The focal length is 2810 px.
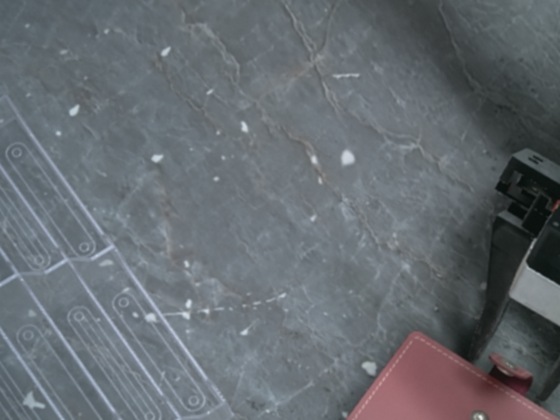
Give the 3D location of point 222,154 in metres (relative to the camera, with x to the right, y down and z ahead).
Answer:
(-0.029, -0.029, 1.449)

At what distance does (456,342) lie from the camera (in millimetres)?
1411

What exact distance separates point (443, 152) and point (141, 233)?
0.161m

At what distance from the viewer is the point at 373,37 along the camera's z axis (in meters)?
1.469

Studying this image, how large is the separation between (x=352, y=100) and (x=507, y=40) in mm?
87

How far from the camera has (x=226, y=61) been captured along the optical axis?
57.74 inches

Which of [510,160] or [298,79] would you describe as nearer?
[510,160]

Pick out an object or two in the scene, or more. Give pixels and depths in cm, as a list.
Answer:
- clear acrylic rack (81,372): 136.4 cm

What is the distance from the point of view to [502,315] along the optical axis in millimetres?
1401

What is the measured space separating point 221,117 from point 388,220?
103mm

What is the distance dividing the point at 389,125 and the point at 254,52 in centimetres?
8.1

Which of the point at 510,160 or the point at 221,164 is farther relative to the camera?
the point at 221,164

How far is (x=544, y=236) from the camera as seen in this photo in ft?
4.170

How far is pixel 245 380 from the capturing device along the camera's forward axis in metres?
1.408

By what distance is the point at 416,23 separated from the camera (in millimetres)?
1471

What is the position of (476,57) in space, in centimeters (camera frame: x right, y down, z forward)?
(10.3, -8.0, 146.3)

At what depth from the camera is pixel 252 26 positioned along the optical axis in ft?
4.833
